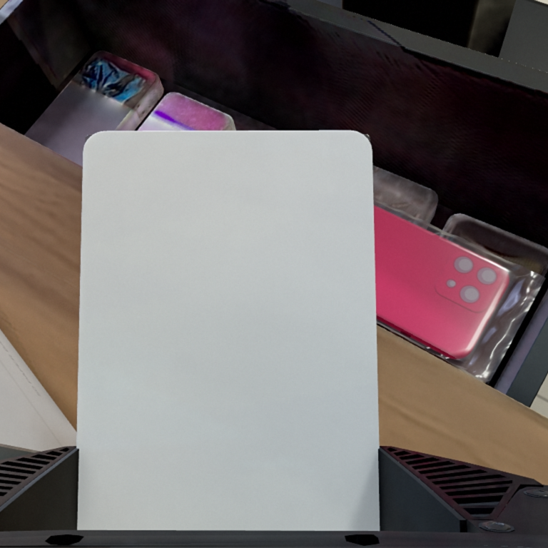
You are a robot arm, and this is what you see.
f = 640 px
Prompt: Which gripper-frame move puts the fingers right at the pink phone case at (437, 275) (metres)? Round it. Answer in JSON. Use signs: + is right and up and forward.
Response: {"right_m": 0.15, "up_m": 0.09, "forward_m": 0.28}

